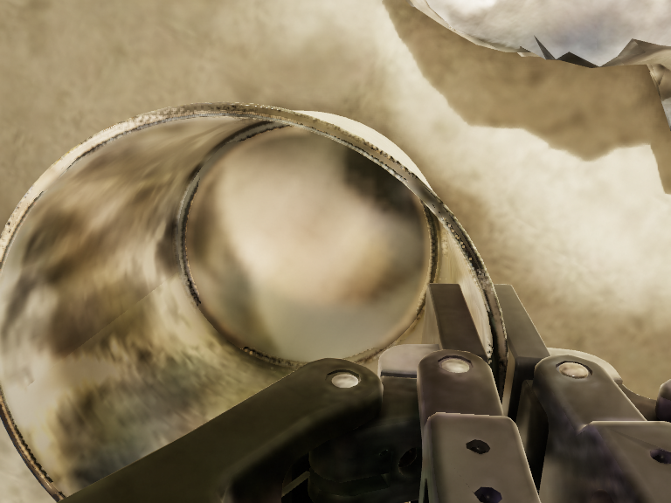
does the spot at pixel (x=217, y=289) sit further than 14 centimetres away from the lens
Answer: Yep.
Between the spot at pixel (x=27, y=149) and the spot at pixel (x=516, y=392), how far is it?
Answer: 17.3 centimetres.
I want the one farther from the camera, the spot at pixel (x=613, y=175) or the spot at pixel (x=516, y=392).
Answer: The spot at pixel (x=613, y=175).
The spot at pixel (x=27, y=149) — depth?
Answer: 23.6 centimetres.
